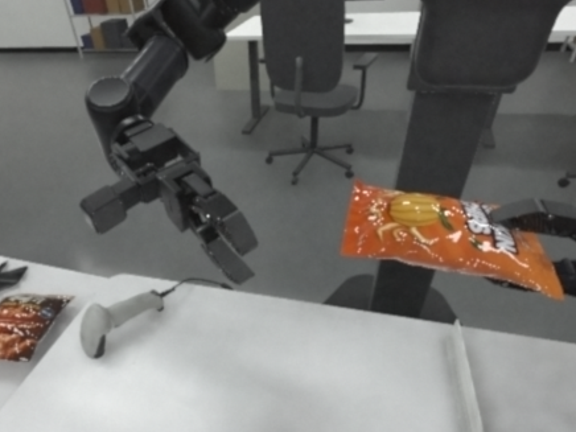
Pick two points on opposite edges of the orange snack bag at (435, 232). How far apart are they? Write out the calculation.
Physical size ≈ 21.4 cm
Opposite edges: (348, 215), (546, 255)
Size in the image = sqrt((546 - 348)^2 + (255 - 215)^2) = 202 px
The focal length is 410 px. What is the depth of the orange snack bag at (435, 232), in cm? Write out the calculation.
Depth = focal length * physical size / size in the image = 410 * 21.4 / 202 = 43.4 cm
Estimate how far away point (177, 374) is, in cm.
69.4
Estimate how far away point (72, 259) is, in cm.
224.5
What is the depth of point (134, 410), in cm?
64.8
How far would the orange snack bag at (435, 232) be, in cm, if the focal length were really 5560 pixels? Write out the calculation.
Depth = focal length * physical size / size in the image = 5560 * 21.4 / 202 = 589.0 cm
